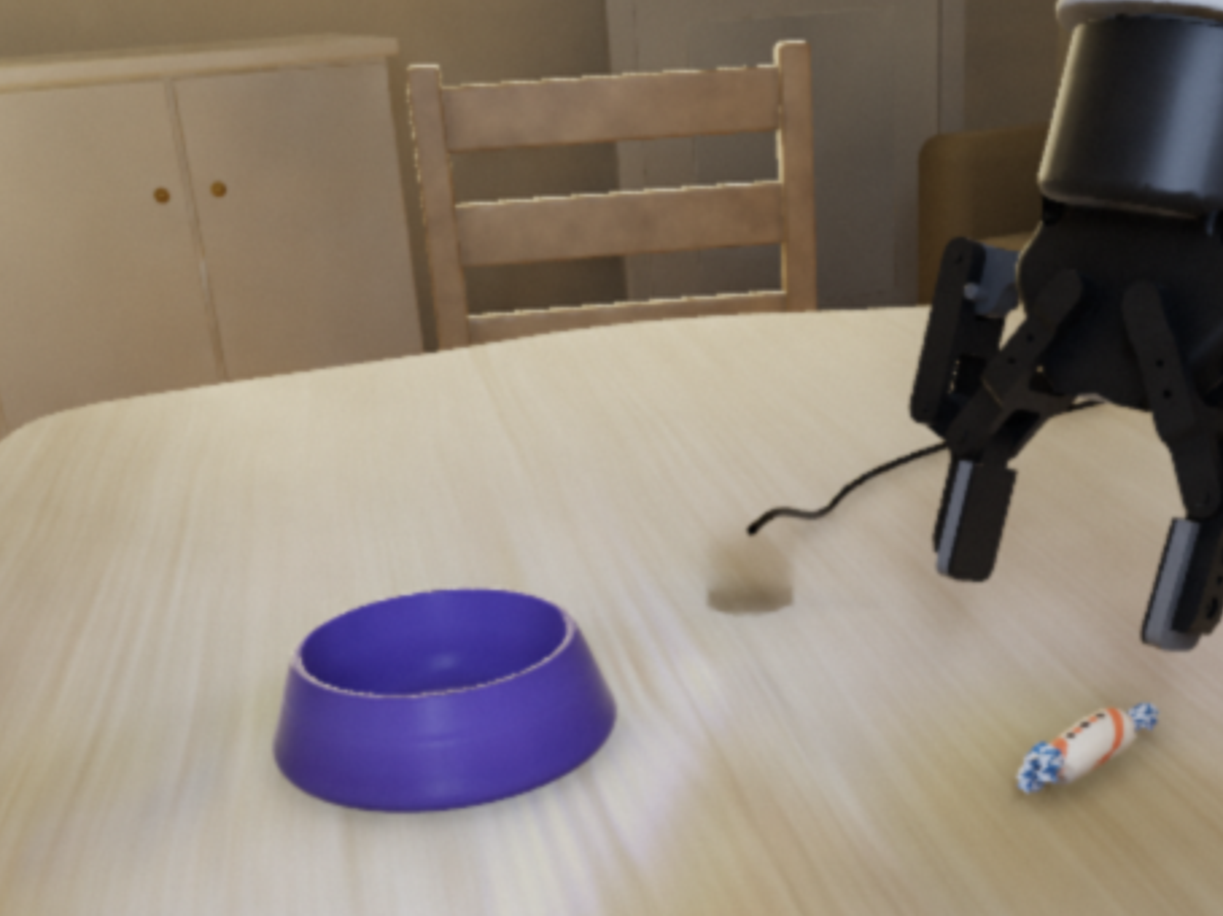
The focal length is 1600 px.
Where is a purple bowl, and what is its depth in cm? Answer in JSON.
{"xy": [488, 731], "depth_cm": 51.7}
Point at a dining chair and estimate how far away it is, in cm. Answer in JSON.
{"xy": [453, 233], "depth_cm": 158.8}
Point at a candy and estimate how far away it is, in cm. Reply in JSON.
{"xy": [1078, 742], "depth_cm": 50.7}
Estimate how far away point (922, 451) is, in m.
0.84
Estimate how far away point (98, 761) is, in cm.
56.7
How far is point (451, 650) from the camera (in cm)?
60.3
